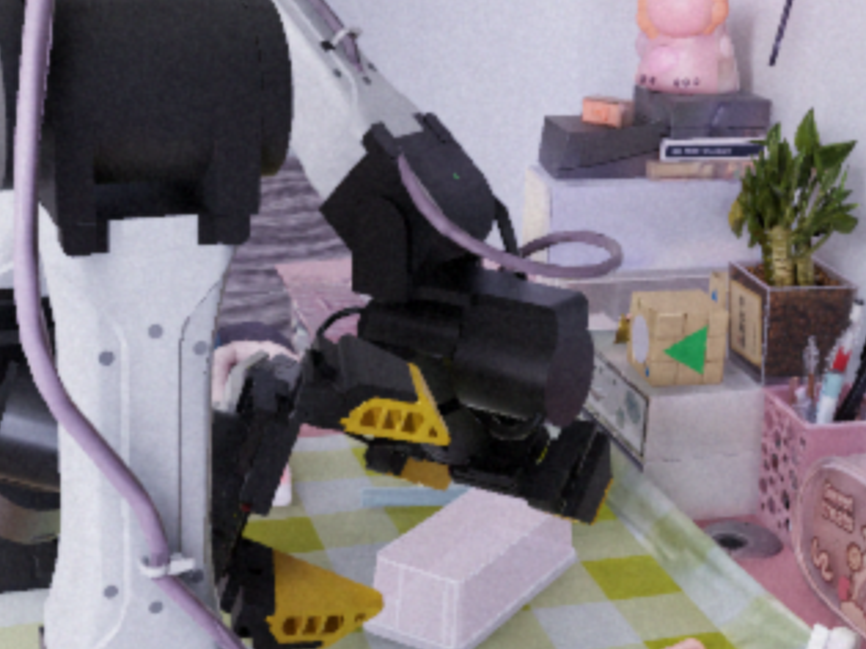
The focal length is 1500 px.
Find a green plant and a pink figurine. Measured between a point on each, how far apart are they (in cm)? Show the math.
Green plant: pixel (784, 290), depth ≈ 104.5 cm
Pink figurine: pixel (707, 67), depth ≈ 115.2 cm
Offset across the image ≈ 18.3 cm
Depth offset = 115.2 - 104.5 = 10.7 cm
Straight-line distance = √(offset across the image² + depth offset²) = √(18.3² + 10.7²) = 21.2 cm
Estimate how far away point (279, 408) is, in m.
0.69
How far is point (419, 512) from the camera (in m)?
1.08
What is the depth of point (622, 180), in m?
1.15
